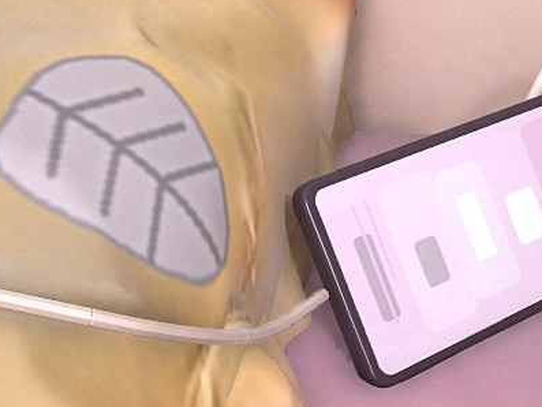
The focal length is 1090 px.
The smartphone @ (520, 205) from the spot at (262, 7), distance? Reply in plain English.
The straight-line distance between the smartphone @ (520, 205) and the spot at (262, 7) is 144 mm.

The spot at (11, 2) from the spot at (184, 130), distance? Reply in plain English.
The straight-line distance between the spot at (11, 2) and the spot at (184, 130) is 93 mm.

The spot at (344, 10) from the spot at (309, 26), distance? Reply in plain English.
The straight-line distance between the spot at (344, 10) and the spot at (309, 26) is 26 mm.

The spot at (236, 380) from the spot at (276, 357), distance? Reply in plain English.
The straight-line distance between the spot at (236, 380) and the spot at (276, 357) is 35 mm.

